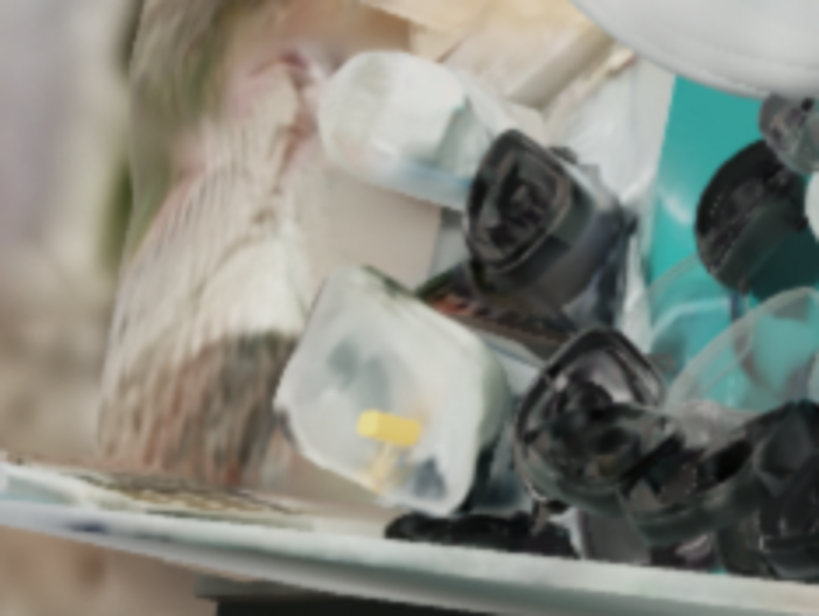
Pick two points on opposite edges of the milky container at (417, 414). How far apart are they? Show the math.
True size ≈ 14.2 cm
Edge pixels: (379, 492), (462, 325)
Size in the image = sqrt((462 - 379)^2 + (492 - 325)^2) = 186 px
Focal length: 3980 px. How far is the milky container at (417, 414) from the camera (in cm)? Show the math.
Depth = focal length * true size / size in the image = 3980 * 14.2 / 186 = 303.8 cm
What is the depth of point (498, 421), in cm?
297.4
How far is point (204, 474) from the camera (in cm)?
323.9
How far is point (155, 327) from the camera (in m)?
3.311
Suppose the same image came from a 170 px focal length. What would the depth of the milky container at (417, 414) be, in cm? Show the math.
Depth = focal length * true size / size in the image = 170 * 14.2 / 186 = 13.0 cm
